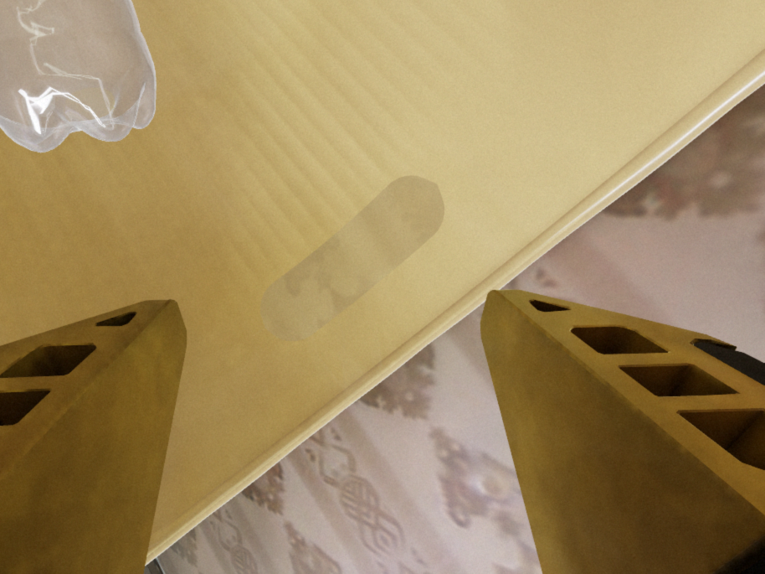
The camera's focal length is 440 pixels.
Report the distance pixel (370, 401) lies ahead of the fingertips along the gripper's heading.
0.059 m
how far do the fingers have to go forward to get to pixel (634, 305)
0.033 m
how much further forward from fingertips to pixel (304, 478)
0.055 m
